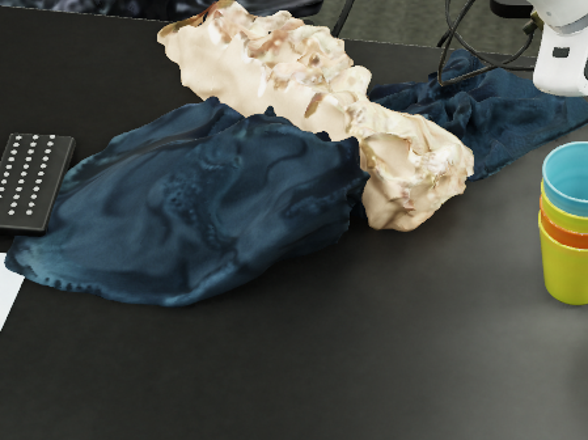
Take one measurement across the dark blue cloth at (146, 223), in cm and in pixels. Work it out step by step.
True size: about 30.9 cm
Edges: (26, 277), (334, 141)
Apparent size = sqrt((334 - 26)^2 + (277 - 141)^2) = 337 px
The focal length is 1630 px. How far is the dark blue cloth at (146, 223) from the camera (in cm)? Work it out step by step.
Distance = focal length * true size / apparent size = 1630 * 30.9 / 337 = 149.5 cm
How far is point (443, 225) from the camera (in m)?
1.55
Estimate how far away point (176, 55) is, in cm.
172.3
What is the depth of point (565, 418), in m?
1.38
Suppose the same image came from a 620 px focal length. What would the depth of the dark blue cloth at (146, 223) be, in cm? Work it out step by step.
Distance = focal length * true size / apparent size = 620 * 30.9 / 337 = 56.8 cm
